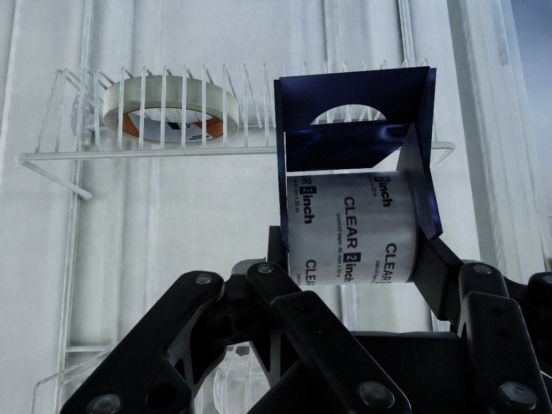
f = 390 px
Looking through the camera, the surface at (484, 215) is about 16.0 inches away.
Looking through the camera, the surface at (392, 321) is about 13.2 inches away.
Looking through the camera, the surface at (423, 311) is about 13.3 inches away.
